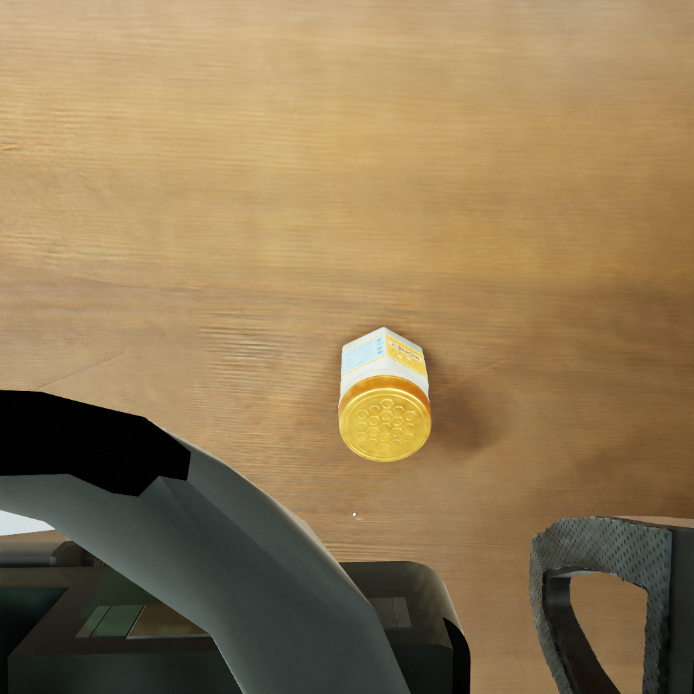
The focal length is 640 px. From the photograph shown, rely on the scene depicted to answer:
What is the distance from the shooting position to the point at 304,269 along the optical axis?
28.7cm

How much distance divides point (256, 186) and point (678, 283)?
0.633 feet

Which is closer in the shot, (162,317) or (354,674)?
(354,674)

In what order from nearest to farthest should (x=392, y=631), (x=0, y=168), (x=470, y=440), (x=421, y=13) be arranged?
(x=392, y=631) < (x=421, y=13) < (x=0, y=168) < (x=470, y=440)

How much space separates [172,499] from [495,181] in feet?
0.879

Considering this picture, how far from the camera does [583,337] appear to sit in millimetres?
302

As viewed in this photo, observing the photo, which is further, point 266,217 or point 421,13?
point 266,217

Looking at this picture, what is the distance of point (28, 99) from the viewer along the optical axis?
0.829 ft

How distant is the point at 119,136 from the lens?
25.9 centimetres

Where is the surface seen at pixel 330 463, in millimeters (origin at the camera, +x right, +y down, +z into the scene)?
(-9, 63, 342)

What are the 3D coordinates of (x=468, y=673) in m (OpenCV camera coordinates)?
(0.013, 0.036, 0.071)

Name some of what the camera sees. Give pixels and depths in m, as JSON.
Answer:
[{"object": "small container", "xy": [388, 348], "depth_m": 0.282}]

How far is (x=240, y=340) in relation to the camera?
1.002 ft

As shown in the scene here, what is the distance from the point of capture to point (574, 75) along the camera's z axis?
0.807 ft

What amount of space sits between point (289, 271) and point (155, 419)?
4.33 inches

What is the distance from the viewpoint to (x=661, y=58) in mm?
243

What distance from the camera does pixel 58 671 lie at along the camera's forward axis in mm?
61

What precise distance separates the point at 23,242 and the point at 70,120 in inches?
2.41
